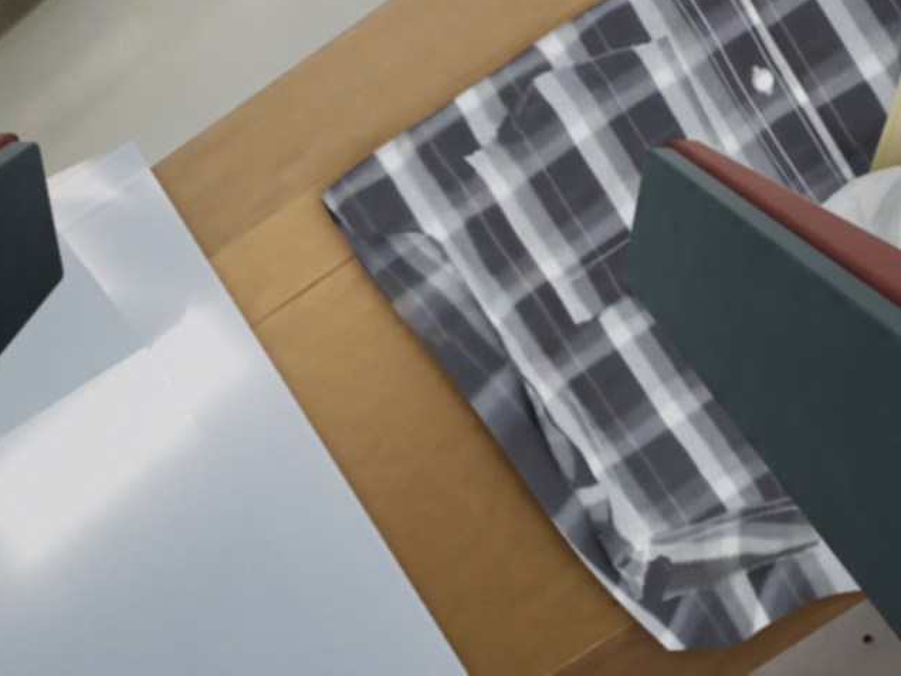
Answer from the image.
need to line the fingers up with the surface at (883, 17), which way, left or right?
Right.
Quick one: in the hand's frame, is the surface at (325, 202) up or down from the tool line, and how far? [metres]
Down 0.10 metres.
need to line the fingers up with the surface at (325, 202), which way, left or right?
Left.
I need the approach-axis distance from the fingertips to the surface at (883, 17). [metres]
0.27 metres.
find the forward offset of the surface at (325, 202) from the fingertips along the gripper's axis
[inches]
10 inches.
